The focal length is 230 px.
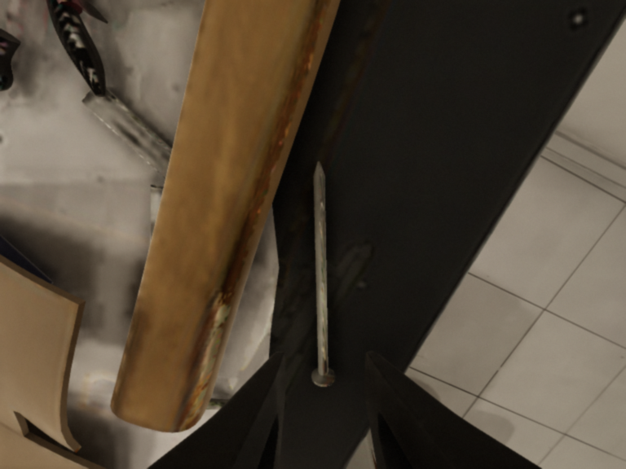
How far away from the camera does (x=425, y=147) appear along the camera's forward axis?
83mm

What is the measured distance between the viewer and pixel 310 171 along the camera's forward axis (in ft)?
0.28

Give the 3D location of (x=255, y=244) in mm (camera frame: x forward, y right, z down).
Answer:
(75, -18, 3)

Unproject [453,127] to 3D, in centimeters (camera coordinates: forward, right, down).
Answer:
(8.1, 4.9, -3.7)

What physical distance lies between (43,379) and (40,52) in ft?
0.34

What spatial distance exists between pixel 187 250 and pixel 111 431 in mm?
117

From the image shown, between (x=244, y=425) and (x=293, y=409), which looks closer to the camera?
(x=244, y=425)

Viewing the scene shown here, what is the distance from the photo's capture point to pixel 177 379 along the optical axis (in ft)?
0.24

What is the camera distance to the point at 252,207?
6.5 cm

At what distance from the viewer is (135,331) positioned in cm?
7.2

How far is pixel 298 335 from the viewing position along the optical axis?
100mm

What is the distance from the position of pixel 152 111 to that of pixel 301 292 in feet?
0.28

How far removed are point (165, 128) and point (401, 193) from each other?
8.7cm

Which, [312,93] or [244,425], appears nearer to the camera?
[244,425]

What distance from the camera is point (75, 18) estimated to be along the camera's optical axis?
6.7cm

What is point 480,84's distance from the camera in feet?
0.26

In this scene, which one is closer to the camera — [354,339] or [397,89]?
[397,89]
